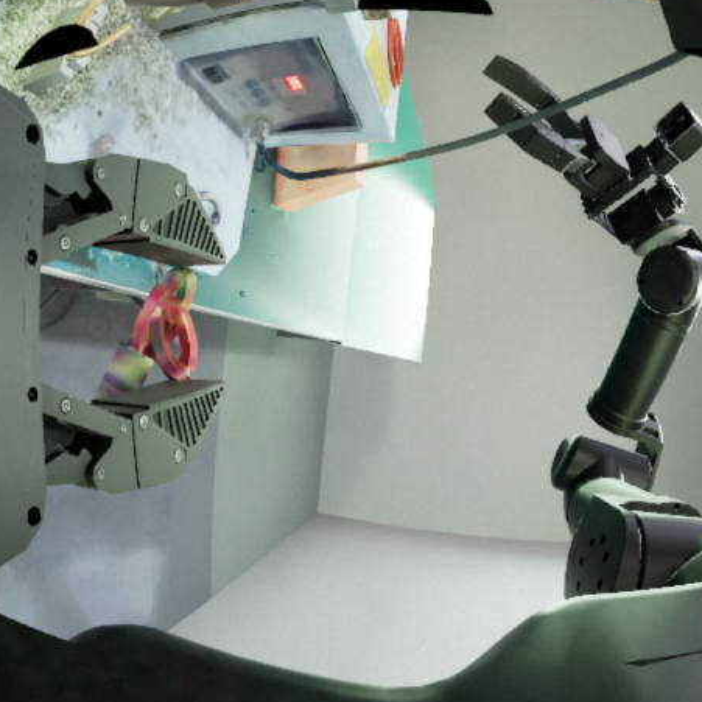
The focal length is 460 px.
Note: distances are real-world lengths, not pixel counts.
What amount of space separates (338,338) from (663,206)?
0.612 meters

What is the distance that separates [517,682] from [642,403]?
1.562 feet

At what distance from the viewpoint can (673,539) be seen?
20.9 cm

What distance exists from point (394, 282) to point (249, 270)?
3.064ft

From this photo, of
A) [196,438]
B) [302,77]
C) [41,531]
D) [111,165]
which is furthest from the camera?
[41,531]

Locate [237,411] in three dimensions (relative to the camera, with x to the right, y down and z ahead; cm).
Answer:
(-53.3, 28.8, 210.6)

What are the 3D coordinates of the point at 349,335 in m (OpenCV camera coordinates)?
(-0.003, -0.032, 0.953)

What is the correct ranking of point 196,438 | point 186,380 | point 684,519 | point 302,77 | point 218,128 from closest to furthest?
point 196,438 → point 186,380 → point 684,519 → point 302,77 → point 218,128

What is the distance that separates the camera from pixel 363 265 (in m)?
1.009

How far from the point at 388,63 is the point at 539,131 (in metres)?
0.149

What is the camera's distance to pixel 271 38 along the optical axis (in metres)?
0.272

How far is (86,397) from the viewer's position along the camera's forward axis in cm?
118.1

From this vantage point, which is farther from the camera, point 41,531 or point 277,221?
point 41,531

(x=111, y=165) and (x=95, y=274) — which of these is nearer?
(x=111, y=165)

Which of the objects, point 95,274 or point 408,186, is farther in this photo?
point 408,186

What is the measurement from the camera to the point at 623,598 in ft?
0.388

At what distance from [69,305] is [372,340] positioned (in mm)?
831

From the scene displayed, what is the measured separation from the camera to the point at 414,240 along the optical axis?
175.2 cm

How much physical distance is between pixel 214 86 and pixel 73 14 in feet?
0.610

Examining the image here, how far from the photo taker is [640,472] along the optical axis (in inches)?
18.45

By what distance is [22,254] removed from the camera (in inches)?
2.54

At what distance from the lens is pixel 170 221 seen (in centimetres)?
14.7

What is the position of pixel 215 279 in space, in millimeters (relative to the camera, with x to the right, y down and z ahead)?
(-136, -70, 443)
